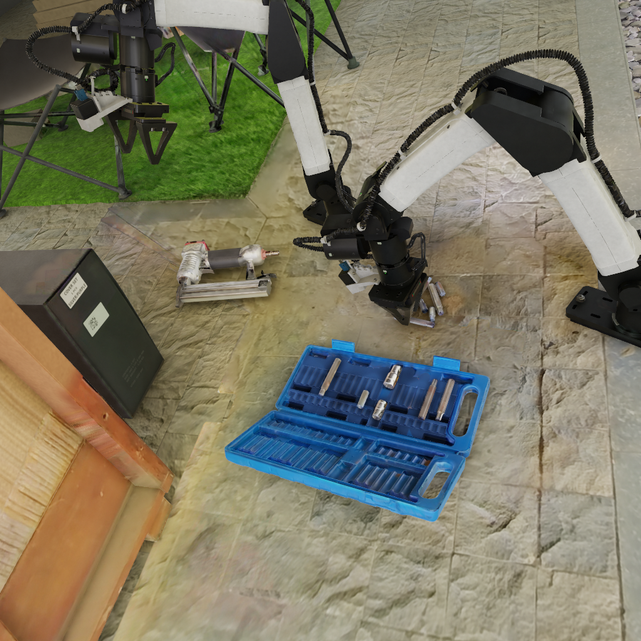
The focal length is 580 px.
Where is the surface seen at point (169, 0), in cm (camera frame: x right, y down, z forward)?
(-23.5, -50.0, 90.4)

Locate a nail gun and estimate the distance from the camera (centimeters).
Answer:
[200, 255], 126.4 centimeters

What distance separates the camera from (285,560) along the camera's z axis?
800 millimetres

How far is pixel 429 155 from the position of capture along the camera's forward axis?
29.33 inches

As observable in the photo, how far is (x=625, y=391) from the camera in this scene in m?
0.835

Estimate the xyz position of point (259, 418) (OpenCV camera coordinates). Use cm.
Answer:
(-10.3, 16.5, 97.5)

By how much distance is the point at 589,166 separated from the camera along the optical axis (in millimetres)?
698

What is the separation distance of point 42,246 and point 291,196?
703 mm

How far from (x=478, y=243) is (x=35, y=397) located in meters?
0.810

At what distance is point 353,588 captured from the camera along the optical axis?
75.0 centimetres

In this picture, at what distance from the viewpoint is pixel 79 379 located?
0.692 metres

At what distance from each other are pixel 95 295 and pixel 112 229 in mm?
624

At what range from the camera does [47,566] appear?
713mm

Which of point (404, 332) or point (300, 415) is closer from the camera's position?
point (300, 415)

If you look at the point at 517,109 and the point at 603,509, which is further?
the point at 603,509

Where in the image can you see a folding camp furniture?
(231, 42)

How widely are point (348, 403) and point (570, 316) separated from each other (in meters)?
0.383

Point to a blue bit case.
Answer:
(310,435)

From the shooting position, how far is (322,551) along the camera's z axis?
31.32 inches

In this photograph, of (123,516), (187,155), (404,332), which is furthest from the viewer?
(187,155)

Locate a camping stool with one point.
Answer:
[14, 62]
